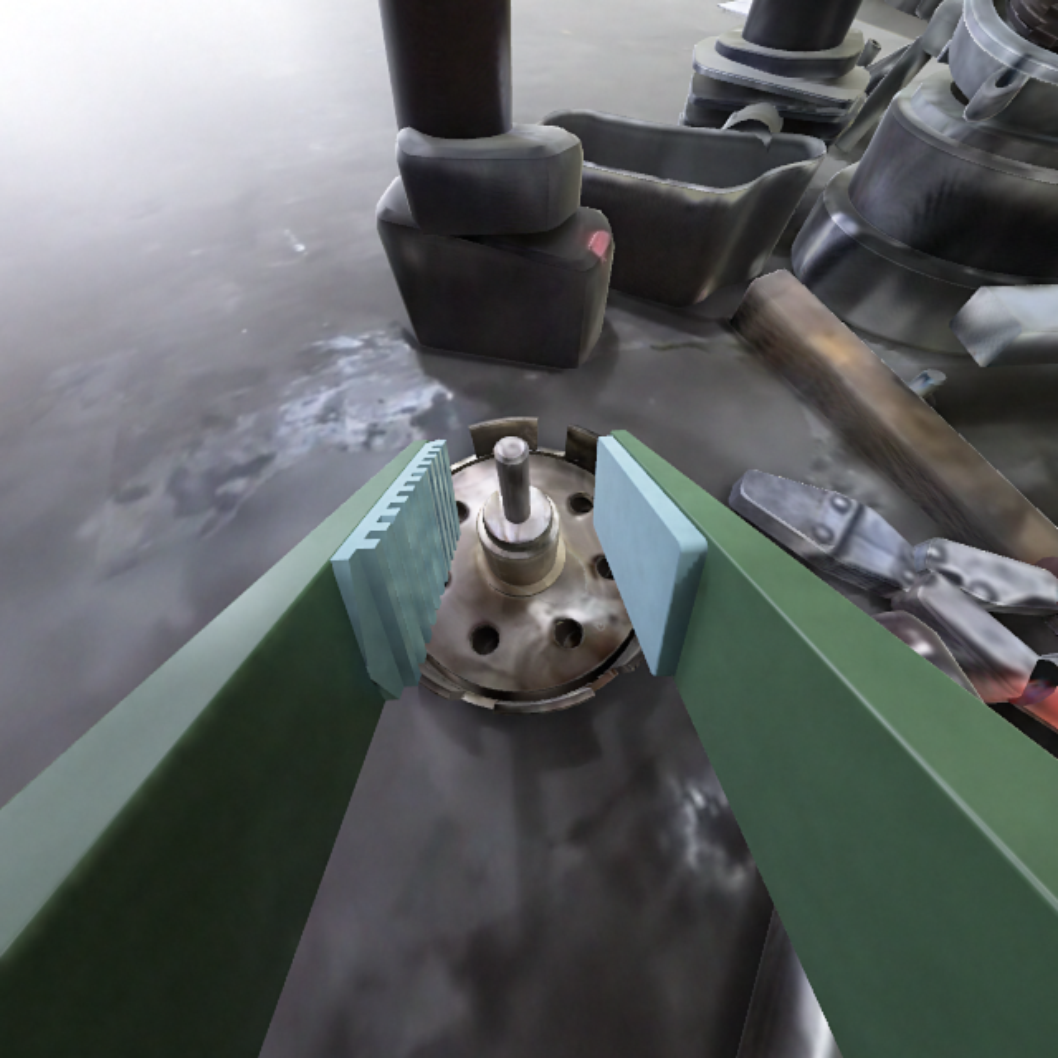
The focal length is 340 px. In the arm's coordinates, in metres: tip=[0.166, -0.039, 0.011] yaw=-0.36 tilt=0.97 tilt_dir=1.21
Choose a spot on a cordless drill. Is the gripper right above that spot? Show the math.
Cordless drill: pixel (476, 230)
Going straight down, the gripper lands at: (526, 544)
Gap right in the picture ~ -0.017 m
Gap up in the picture ~ 0.162 m
Picture right, in the arm's axes = (cos(yaw), sin(yaw)) = (cos(-0.36), sin(-0.36)) = (0.936, -0.352)
Picture up, in the arm's axes = (-sin(yaw), cos(yaw)) = (0.352, 0.936)
Move = gap right * picture right + gap up * picture up = -0.017 * (0.936, -0.352) + 0.162 * (0.352, 0.936) = (0.041, 0.158) m
Target = tip + move = (0.166, -0.039) + (0.041, 0.158) = (0.207, 0.119) m
Distance to move = sqrt(0.041**2 + 0.158**2) = 0.163 m
Lined up (within 0.02 m)? 0.163 >= 0.02, so no
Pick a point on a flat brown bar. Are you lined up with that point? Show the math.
Flat brown bar: pixel (885, 424)
Going straight down, the gripper lands at: (526, 544)
Gap right in the picture ~ 0.192 m
Gap up in the picture ~ 0.075 m
Picture right, in the arm's axes = (cos(yaw), sin(yaw)) = (cos(-0.36), sin(-0.36)) = (0.936, -0.352)
Picture up, in the arm's axes = (-sin(yaw), cos(yaw)) = (0.352, 0.936)
Move = gap right * picture right + gap up * picture up = 0.192 * (0.936, -0.352) + 0.075 * (0.352, 0.936) = (0.206, 0.003) m
Target = tip + move = (0.166, -0.039) + (0.206, 0.003) = (0.372, -0.036) m
Distance to move = sqrt(0.206**2 + 0.003**2) = 0.206 m
Lined up (within 0.02 m)? 0.206 >= 0.02, so no
